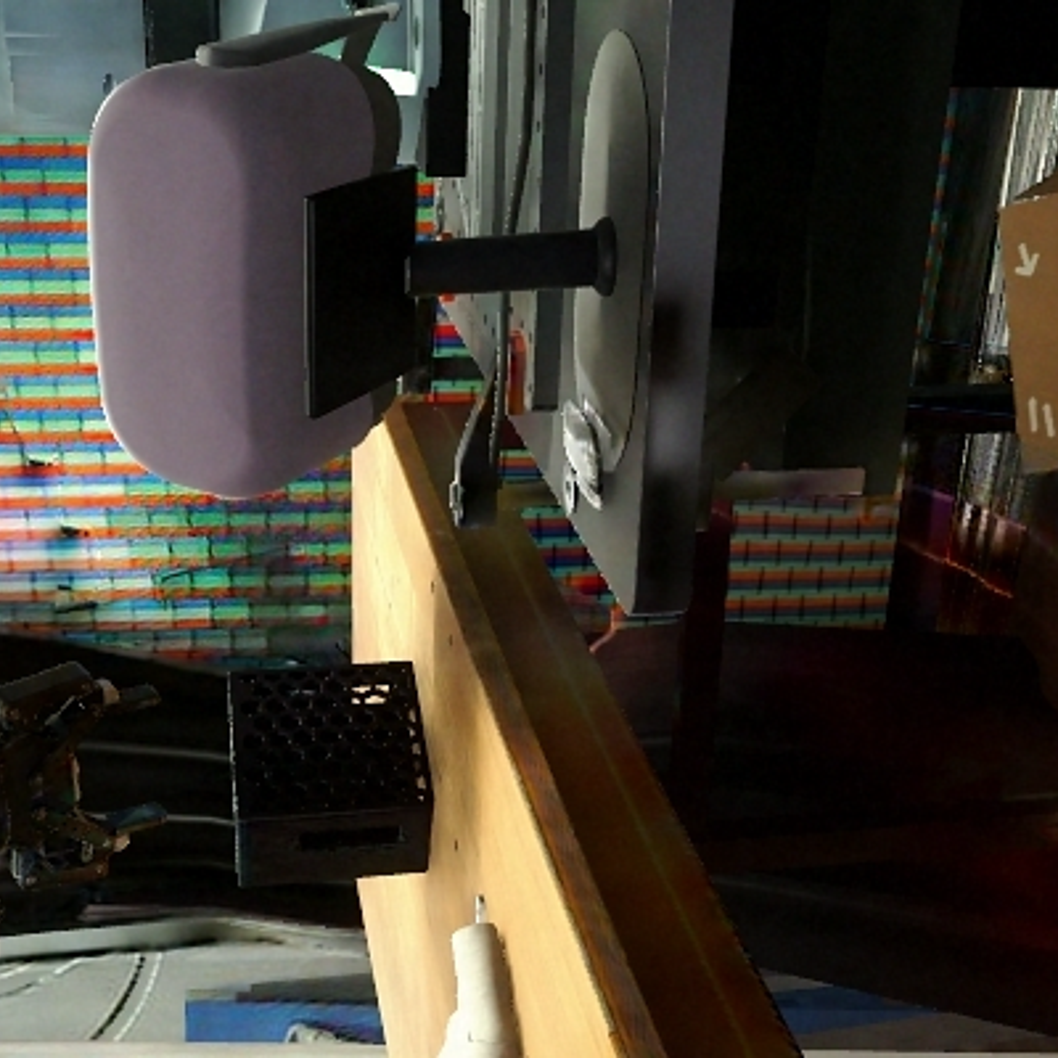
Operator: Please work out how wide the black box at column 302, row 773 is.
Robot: Something like 5.3 in.
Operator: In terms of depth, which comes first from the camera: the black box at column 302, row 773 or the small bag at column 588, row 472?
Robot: Closer: the small bag
